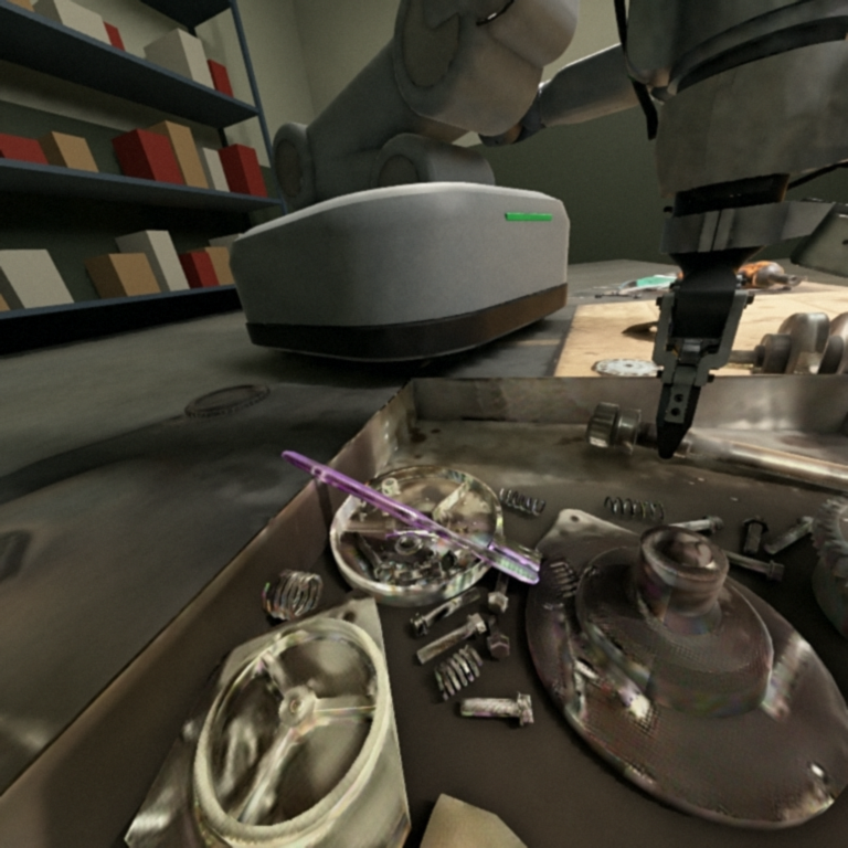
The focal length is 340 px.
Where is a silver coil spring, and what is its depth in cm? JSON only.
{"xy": [303, 585], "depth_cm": 16.8}
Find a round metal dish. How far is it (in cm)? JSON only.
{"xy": [414, 552], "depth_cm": 20.1}
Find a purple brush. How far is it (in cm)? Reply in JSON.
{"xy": [521, 565], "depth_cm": 17.3}
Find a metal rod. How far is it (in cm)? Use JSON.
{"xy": [797, 466], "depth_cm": 22.1}
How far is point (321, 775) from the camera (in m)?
0.11
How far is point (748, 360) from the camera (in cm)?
31.5
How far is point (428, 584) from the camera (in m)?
0.17
